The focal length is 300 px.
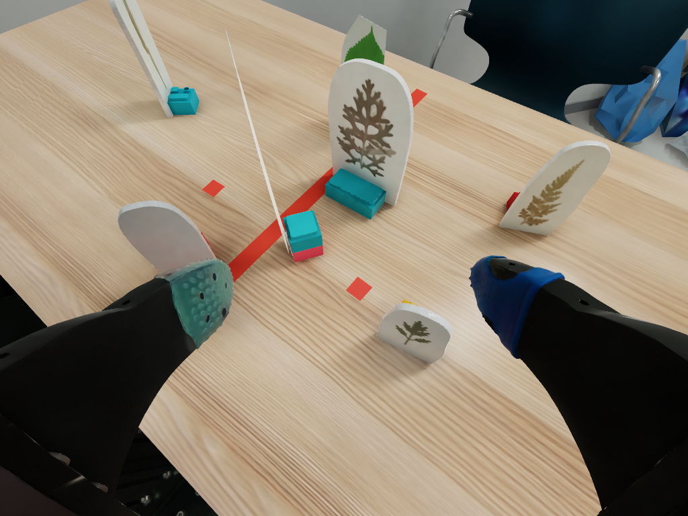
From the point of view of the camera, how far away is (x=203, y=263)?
4.18 inches

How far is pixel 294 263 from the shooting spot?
321 mm

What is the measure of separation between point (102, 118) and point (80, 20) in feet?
1.011

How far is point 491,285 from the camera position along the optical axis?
10.2 cm

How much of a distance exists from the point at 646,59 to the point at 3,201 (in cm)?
119.8

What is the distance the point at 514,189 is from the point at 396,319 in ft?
0.849

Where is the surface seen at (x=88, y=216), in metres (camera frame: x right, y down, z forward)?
(-0.291, -0.048, 0.346)

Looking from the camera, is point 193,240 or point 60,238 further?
point 60,238

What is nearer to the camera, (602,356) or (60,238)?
(602,356)

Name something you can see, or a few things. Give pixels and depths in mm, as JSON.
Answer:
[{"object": "branched leaf white card", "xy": [367, 152], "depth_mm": 316}, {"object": "fern leaf white card", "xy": [566, 168], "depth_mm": 274}, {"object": "white rounded slab", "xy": [173, 228], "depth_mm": 250}, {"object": "narrow brown leaf white card", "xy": [142, 50], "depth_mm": 362}]

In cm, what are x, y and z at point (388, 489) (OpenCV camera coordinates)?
(3.3, 17.5, 22.9)

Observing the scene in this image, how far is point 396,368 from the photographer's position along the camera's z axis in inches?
10.70

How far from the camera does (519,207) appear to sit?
1.053 feet

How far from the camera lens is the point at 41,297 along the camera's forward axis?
298 mm

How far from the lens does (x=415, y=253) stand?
33.0 centimetres

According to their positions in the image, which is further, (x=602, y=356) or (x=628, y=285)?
(x=628, y=285)

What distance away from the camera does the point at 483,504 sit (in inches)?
8.90

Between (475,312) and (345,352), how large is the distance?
13.4 centimetres
